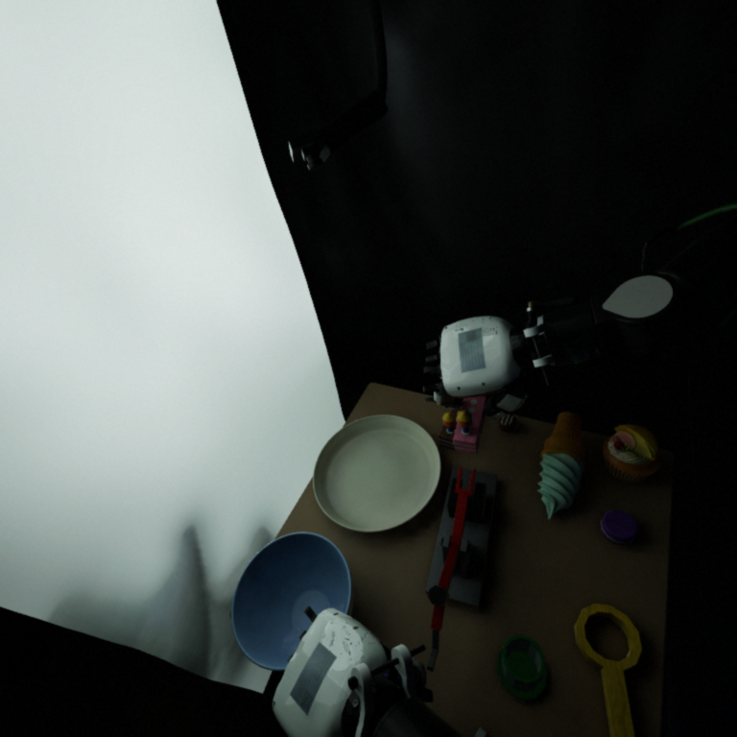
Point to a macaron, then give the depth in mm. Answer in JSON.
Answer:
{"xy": [625, 525], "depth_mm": 508}

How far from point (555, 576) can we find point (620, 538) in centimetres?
9.0

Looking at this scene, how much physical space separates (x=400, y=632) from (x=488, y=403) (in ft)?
0.996

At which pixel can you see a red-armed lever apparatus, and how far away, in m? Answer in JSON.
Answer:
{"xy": [462, 573], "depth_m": 0.510}

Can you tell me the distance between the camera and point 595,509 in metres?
0.550

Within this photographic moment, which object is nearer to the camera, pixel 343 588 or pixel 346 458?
pixel 343 588

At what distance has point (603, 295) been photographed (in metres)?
0.403

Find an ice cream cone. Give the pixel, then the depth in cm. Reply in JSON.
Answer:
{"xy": [566, 448], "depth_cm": 56.1}

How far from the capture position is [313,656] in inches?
13.34

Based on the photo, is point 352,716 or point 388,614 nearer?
point 352,716

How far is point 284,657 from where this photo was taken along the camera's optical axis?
48.8 cm

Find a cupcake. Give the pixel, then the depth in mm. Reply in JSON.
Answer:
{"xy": [633, 464], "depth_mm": 535}

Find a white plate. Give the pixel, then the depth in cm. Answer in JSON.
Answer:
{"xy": [355, 463], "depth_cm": 67.3}

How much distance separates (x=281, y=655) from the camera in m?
0.491

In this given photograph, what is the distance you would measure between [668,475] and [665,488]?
2.2 centimetres

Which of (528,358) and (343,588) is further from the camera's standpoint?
(343,588)

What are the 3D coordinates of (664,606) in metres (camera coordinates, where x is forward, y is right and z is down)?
(0.464, 0.329, 0.264)

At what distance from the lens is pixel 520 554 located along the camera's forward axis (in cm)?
53.3

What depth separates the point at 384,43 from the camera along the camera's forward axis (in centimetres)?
46.0

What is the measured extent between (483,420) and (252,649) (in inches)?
15.67

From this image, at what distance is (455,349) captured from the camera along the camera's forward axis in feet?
1.611

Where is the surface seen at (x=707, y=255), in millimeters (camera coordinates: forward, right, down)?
(371, 301, -100)

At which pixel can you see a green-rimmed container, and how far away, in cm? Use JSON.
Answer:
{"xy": [526, 657], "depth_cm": 45.5}
